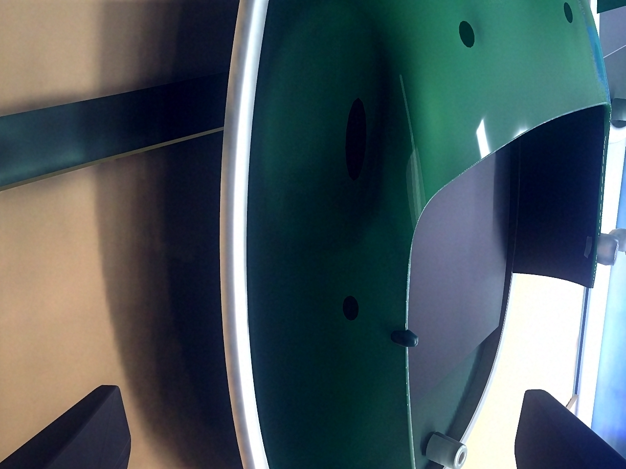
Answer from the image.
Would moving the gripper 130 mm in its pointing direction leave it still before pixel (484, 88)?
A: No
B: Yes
A
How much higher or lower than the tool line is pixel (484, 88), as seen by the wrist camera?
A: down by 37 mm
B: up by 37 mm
B
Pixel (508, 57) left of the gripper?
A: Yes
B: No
B
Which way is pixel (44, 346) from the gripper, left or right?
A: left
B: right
A
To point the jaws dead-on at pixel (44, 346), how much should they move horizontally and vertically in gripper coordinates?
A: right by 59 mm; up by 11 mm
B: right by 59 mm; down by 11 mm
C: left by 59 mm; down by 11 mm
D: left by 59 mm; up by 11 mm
C
